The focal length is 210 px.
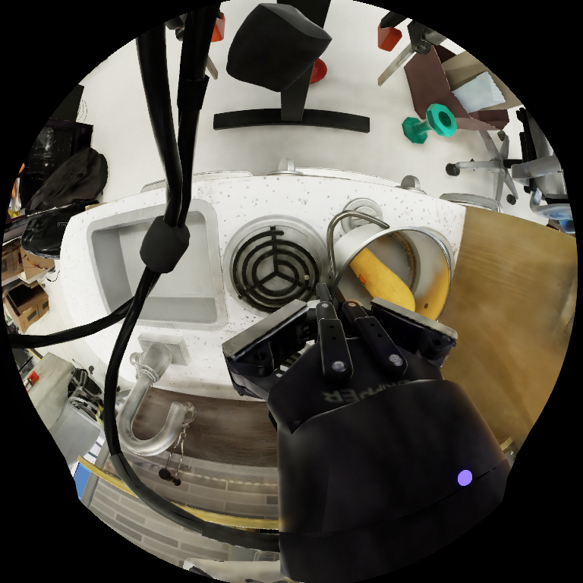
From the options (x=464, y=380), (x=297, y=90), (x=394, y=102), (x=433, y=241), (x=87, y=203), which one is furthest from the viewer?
(x=87, y=203)

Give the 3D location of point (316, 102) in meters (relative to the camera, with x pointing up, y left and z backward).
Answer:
(0.729, -0.095, -0.552)

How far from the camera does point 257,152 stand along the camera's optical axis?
64.1cm

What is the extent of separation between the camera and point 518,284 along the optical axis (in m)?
0.134

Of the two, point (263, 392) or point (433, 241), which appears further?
point (433, 241)

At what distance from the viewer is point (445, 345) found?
0.086 m

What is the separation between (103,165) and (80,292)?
31.71 inches

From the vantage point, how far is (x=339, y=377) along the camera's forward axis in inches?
2.81

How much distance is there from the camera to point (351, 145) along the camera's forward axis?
24.88 inches

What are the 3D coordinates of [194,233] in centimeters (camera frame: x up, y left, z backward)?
(9.2, 15.3, -29.1)

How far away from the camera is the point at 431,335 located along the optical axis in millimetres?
94

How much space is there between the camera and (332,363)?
0.077 metres

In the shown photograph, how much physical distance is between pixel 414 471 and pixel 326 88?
979 mm

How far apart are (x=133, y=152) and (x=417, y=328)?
1120 millimetres

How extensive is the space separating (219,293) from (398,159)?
0.865 metres

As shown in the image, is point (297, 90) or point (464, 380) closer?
point (464, 380)

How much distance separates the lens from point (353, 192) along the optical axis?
0.212m
